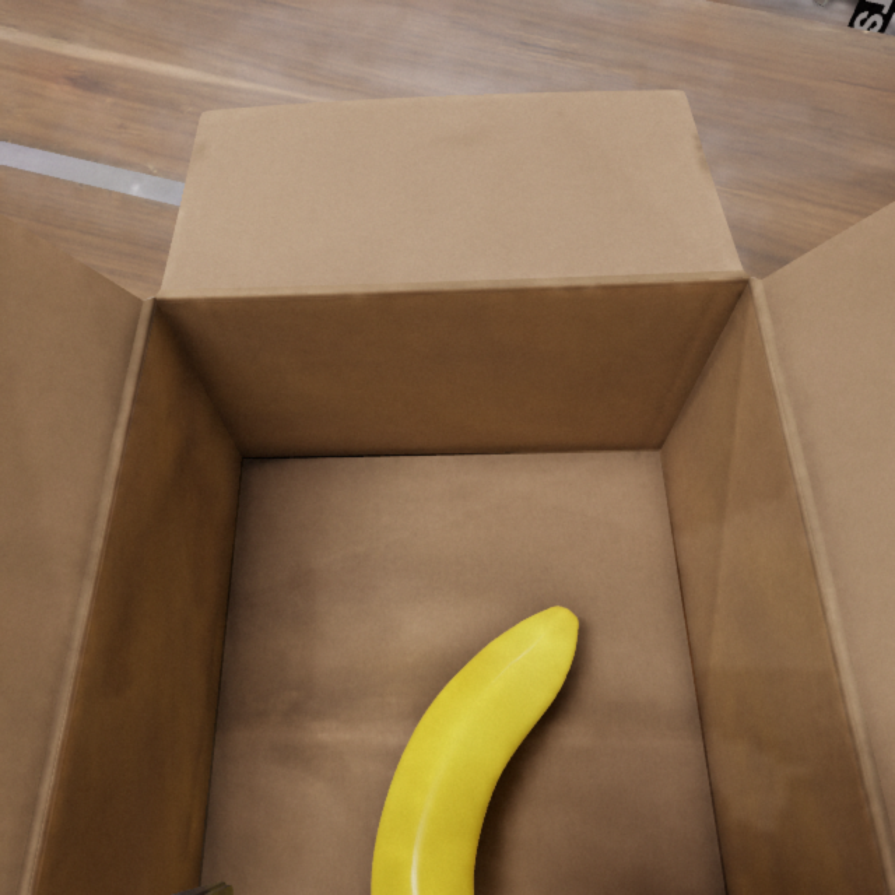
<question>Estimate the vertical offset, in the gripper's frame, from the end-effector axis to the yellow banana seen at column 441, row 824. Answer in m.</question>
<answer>0.087 m down</answer>
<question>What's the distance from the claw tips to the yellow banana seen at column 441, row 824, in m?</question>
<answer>~0.141 m</answer>
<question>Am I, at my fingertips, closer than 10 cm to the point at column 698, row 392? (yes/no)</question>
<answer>no</answer>
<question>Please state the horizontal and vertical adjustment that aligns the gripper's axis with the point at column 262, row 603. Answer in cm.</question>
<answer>9.2 cm to the left and 4.9 cm down</answer>
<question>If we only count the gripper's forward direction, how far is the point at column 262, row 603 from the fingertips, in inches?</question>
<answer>~7.6 in</answer>
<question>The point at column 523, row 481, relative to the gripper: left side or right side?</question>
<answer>right</answer>
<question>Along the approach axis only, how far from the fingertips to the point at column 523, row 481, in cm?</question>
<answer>~24.1 cm</answer>
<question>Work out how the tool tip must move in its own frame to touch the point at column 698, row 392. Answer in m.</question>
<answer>0.094 m to the right, 0.047 m up and 0.210 m forward</answer>
